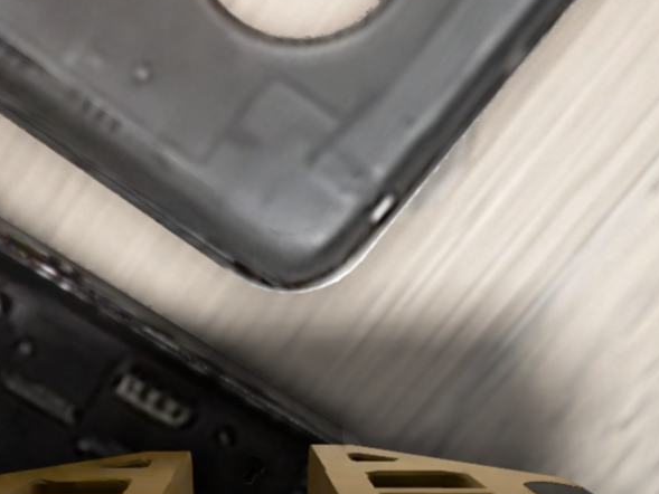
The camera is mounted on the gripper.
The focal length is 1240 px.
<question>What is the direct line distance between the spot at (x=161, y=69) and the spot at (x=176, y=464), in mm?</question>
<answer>47</answer>
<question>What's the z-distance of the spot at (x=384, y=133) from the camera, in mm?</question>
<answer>152</answer>
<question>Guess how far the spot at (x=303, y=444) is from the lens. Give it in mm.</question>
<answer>161</answer>
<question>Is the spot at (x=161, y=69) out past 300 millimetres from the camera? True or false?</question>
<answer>False</answer>
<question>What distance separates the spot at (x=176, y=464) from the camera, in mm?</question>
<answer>141</answer>
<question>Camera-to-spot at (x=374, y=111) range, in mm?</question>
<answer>151</answer>
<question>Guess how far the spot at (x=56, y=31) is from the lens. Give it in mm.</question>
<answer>146</answer>
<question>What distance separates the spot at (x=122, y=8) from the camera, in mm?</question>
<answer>145</answer>
